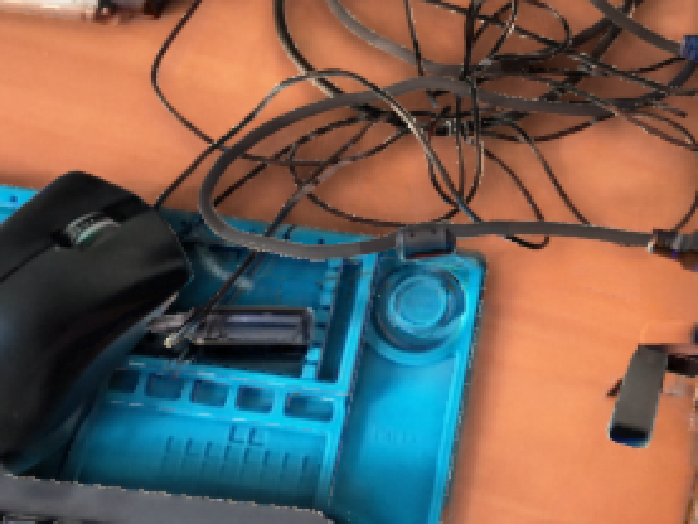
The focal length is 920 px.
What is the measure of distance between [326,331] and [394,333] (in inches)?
1.11

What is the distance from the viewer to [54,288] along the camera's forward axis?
0.368 m

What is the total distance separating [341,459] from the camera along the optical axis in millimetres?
369

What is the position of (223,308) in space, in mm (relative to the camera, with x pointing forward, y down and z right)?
(387, 19, -49)

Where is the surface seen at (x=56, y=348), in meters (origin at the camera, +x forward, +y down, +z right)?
(0.363, 0.033, -0.105)

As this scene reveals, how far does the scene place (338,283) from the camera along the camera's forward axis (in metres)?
0.400

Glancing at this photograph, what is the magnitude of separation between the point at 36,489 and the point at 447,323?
0.549 feet

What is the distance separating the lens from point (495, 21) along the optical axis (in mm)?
429

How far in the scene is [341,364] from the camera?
37.8 centimetres

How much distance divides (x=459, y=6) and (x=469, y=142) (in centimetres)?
7.0

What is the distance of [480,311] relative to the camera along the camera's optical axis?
385 millimetres

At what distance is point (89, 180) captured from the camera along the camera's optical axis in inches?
15.86

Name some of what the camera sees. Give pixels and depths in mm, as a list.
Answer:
- black mouse (8,333): 362 mm
- dark grey cable (422,235): 354 mm

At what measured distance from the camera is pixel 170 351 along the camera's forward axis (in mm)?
401

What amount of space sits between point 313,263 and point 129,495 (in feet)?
0.389
